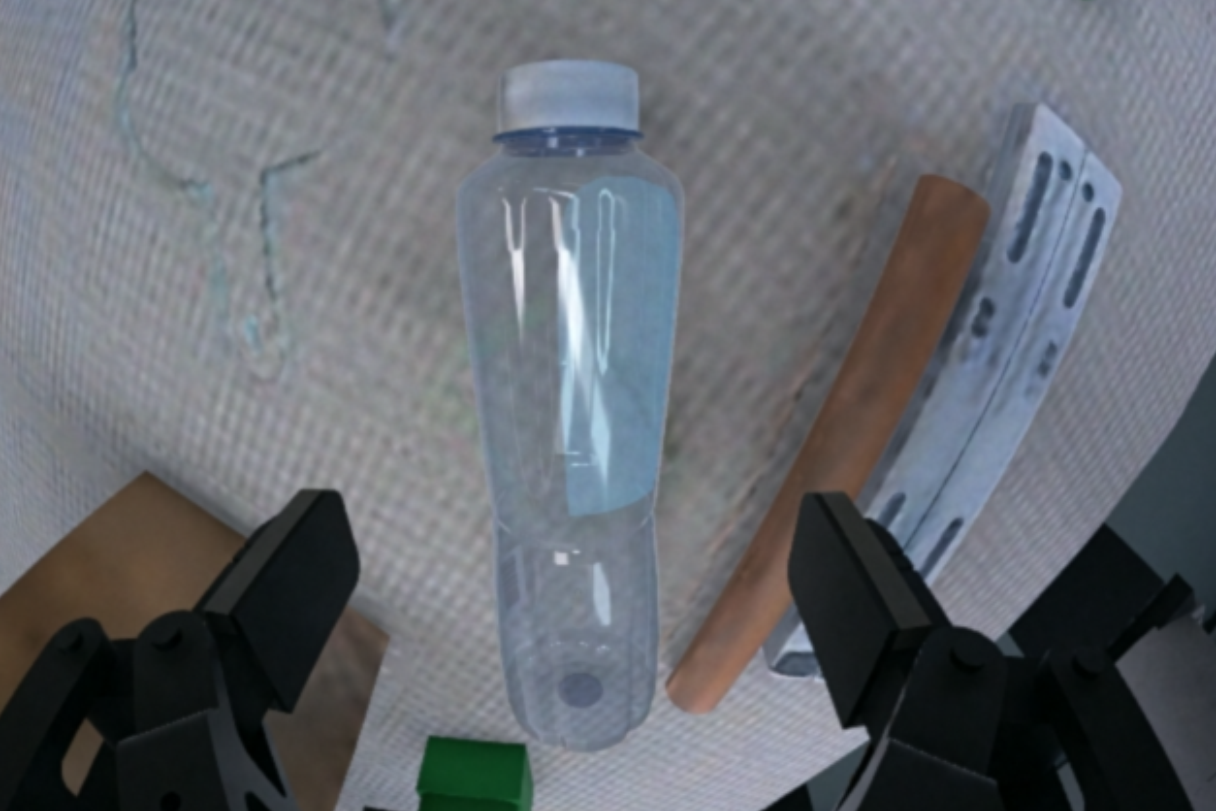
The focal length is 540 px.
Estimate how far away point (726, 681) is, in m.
0.221
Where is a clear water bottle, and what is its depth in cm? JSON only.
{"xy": [580, 410], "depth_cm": 12.8}
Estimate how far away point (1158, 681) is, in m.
0.232
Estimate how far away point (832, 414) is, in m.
0.174
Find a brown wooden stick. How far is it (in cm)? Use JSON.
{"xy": [943, 226], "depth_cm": 13.8}
